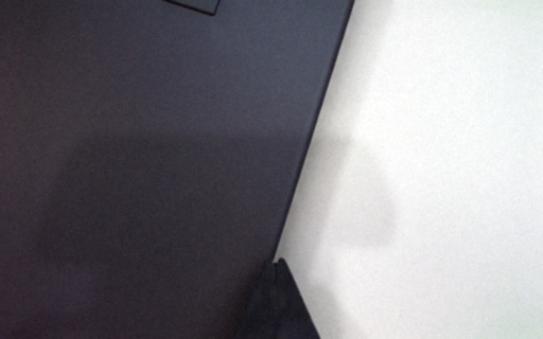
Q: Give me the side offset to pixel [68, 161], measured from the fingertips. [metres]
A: That's 0.045m to the left.
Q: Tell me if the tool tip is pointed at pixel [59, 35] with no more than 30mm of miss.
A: Nope
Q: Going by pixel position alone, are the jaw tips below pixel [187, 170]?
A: Yep.
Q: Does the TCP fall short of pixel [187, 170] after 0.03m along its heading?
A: Nope
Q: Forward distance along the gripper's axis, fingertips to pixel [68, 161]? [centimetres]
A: 1.8cm more.
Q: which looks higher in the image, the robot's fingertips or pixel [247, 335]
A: In the image, the robot's fingertips appear higher than pixel [247, 335].
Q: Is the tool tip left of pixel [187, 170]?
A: Nope
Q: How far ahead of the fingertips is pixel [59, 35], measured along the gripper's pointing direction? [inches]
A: Pixel [59, 35]: 1.6in.
